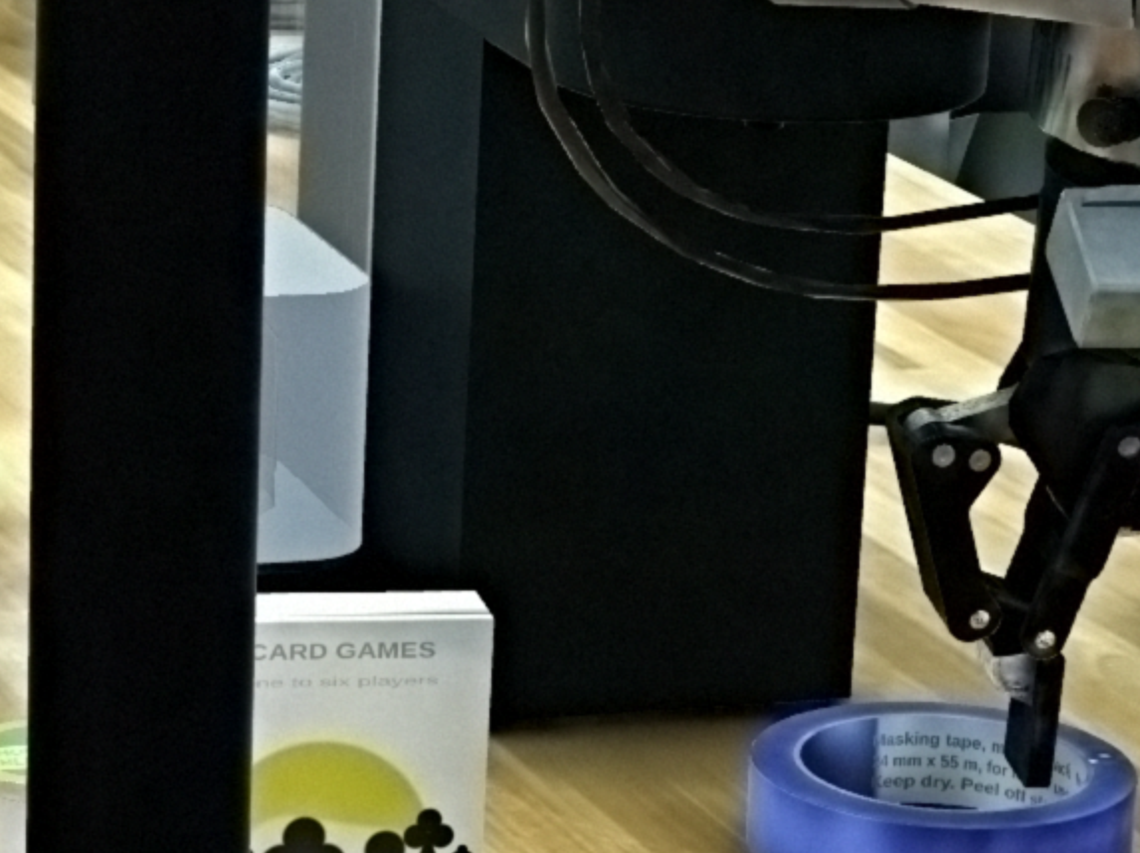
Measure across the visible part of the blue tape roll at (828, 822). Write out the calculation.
Actual size ≈ 10.1 cm
Edge pixels: (748, 796), (1133, 823)
Size in pixels = √((1133 − 748)² + (823 − 796)²) = 386 px
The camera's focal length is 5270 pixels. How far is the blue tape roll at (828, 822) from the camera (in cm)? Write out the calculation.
Depth = focal length × actual size / size in pixels = 5270 × 10.1 / 386 = 137.9 cm
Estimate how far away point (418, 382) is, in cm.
148.5
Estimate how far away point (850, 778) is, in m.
1.43
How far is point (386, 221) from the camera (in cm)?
150.7
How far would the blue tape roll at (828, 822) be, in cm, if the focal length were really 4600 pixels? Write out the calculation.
Depth = focal length × actual size / size in pixels = 4600 × 10.1 / 386 = 120.4 cm
